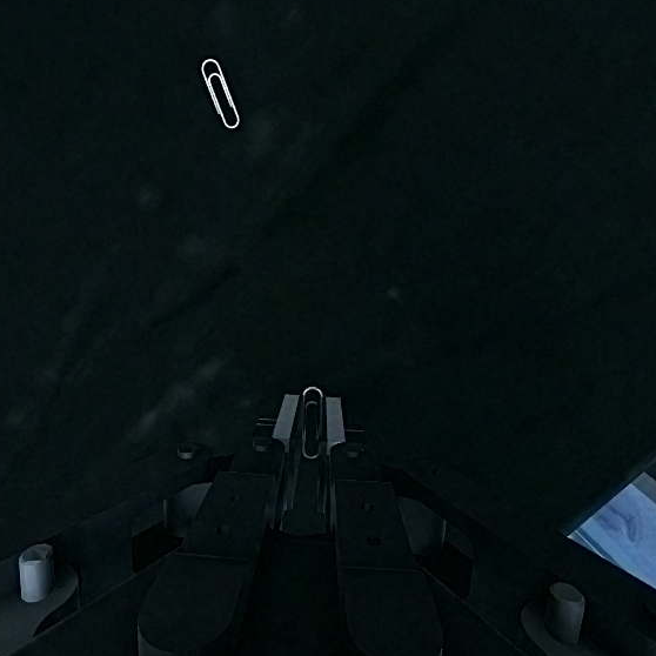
Q1. Of the two, the spot at 289,476 and the spot at 131,581, which is closest to the camera?
A1. The spot at 131,581.

Q2. Estimate depth: the spot at 473,519. Roughly is fine. Say it as you would aloud.
A2. Nine centimetres.

Q3. Out of the spot at 426,466 and the spot at 582,564, which is closer in?
A3. The spot at 582,564.

Q4. Let me check the distance from the spot at 238,573 to the spot at 426,466. Roughly is fine. Say it as you would aloud.
A4. Six centimetres.

